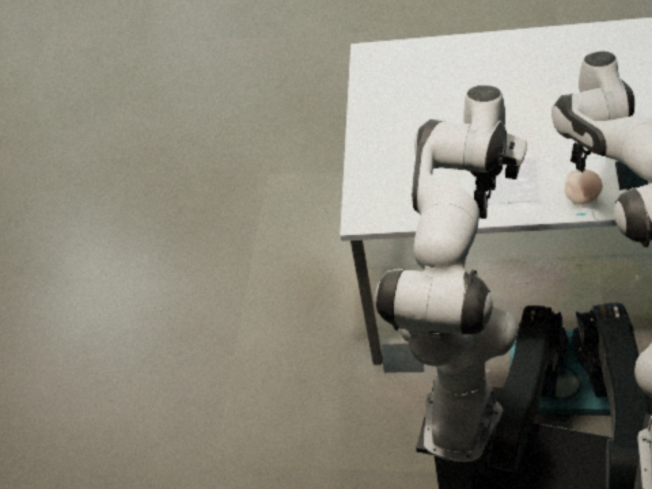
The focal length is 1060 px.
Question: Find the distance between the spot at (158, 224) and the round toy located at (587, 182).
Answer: Around 1.82 m

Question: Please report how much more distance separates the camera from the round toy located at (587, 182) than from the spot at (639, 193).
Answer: Around 0.64 m

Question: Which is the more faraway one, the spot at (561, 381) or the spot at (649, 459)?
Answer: The spot at (561, 381)

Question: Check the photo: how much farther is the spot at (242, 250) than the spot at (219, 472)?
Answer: Around 0.57 m

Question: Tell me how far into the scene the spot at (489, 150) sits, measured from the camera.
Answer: Around 2.17 m

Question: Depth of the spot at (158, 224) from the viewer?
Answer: Around 4.02 m

